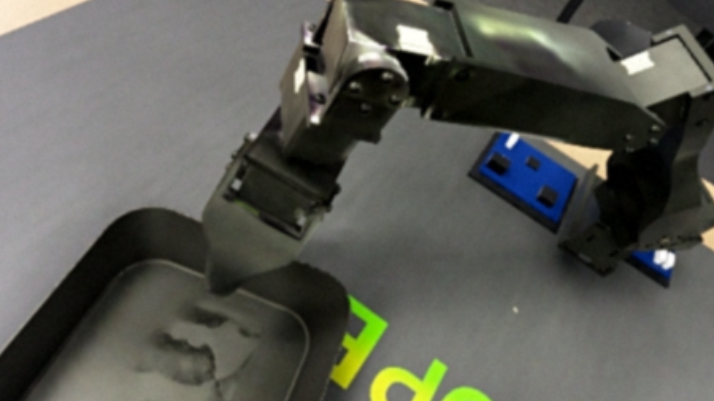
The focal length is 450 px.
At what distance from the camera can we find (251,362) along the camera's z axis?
0.722 ft

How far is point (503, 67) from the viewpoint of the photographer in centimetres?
11.9

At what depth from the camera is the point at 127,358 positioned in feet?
0.693

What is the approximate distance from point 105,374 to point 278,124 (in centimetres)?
13.7

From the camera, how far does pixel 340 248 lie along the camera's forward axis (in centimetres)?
26.3

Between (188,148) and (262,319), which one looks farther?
(188,148)

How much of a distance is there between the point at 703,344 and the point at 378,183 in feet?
0.786

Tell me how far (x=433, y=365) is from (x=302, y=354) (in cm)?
6.9

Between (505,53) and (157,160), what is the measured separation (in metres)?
0.212

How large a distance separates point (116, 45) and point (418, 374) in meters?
0.276

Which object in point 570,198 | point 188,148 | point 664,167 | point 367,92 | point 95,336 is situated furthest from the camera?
point 570,198

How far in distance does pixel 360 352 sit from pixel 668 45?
0.627ft

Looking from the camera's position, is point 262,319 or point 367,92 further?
point 262,319

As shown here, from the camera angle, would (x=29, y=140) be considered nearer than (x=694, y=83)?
No

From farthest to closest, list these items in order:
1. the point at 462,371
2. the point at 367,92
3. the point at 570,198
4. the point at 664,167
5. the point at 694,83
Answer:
the point at 570,198 → the point at 462,371 → the point at 664,167 → the point at 694,83 → the point at 367,92

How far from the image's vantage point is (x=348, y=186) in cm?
28.7

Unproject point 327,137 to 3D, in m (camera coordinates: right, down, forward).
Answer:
(-0.009, -0.020, 0.140)

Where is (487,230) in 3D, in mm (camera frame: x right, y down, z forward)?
(87, 20, 292)

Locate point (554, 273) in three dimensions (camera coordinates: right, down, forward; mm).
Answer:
(129, 48, 286)

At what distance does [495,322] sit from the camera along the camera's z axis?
0.259m

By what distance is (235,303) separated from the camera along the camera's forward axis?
23.3 centimetres

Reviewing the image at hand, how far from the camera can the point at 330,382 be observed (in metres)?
0.224

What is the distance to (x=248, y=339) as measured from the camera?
0.738 ft
